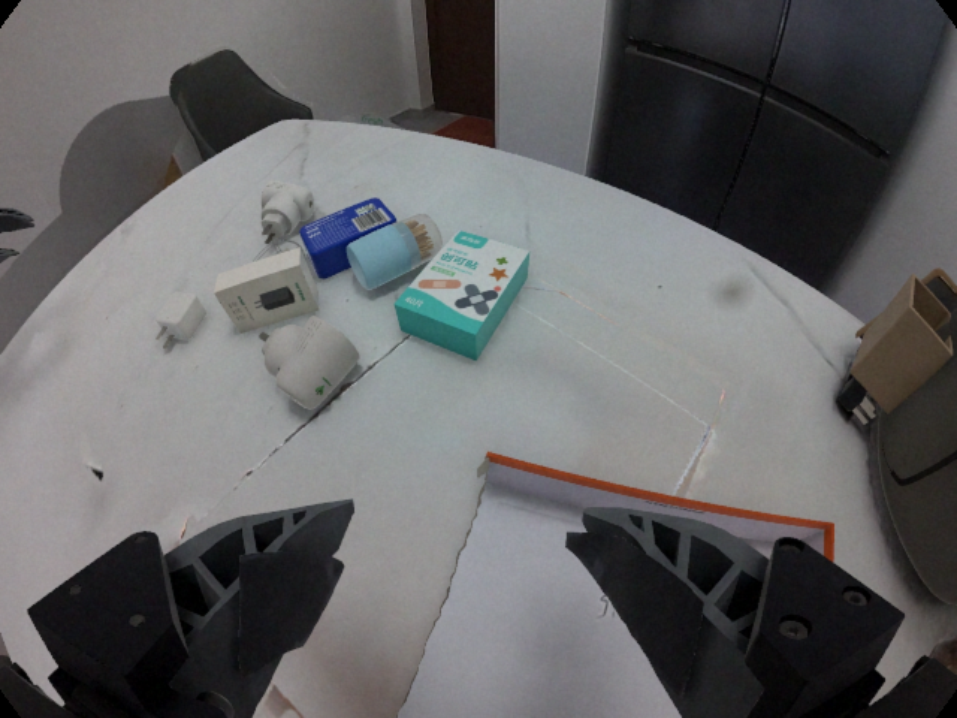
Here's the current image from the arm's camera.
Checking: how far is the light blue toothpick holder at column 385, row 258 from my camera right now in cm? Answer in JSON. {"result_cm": 30.8}
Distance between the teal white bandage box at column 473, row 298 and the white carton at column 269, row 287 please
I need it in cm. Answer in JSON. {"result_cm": 16.3}
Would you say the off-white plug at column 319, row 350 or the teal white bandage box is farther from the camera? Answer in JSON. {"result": "teal white bandage box"}
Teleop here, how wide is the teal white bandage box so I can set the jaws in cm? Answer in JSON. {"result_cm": 7.2}
